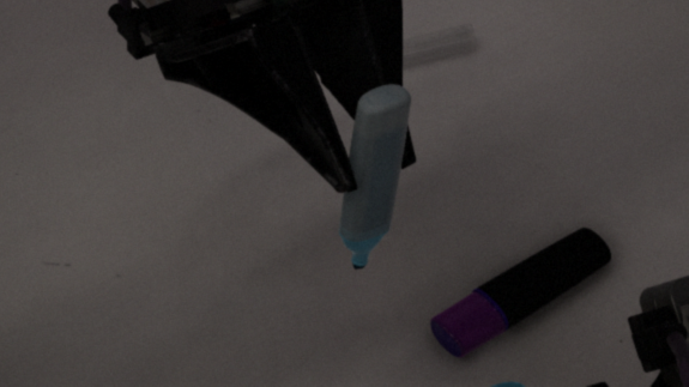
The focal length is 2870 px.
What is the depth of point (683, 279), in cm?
114.2
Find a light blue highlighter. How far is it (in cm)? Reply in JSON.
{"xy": [380, 174], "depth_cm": 122.6}
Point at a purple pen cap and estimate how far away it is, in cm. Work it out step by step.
Pixel: (482, 326)
Edge pixels: (439, 342), (494, 308)
Size in the image = sqrt((494 - 439)**2 + (342 - 308)**2) = 65 px
Physical size ~ 3.3 cm
Depth = focal length * physical size / size in the image = 2870 * 3.3 / 65 = 145.7 cm
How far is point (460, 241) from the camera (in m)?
1.51
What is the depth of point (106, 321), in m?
1.47
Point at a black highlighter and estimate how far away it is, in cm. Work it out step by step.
Pixel: (566, 260)
Edge pixels: (532, 255), (557, 297)
Size in the image = sqrt((557 - 532)**2 + (297 - 255)**2) = 49 px
Physical size ~ 2.6 cm
Depth = focal length * physical size / size in the image = 2870 * 2.6 / 49 = 152.3 cm
